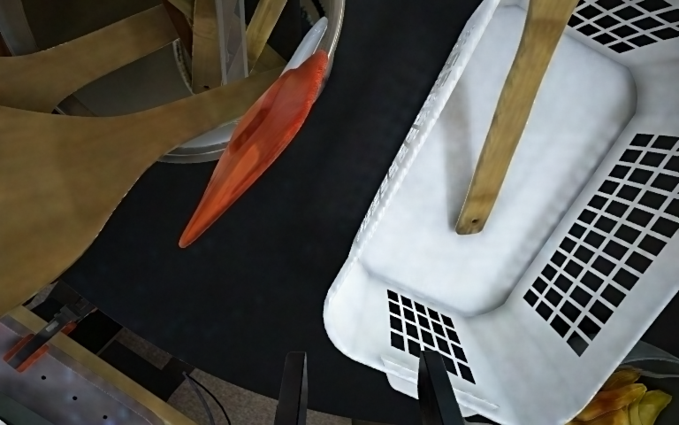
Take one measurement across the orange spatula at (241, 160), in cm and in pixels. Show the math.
Physical size: about 7.4 cm
Edge pixels: (178, 243), (325, 52)
Apparent size = sqrt((325 - 178)^2 + (243 - 52)^2) = 241 px
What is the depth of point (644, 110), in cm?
30.0
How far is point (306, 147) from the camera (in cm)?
32.2
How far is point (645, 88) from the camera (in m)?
0.295
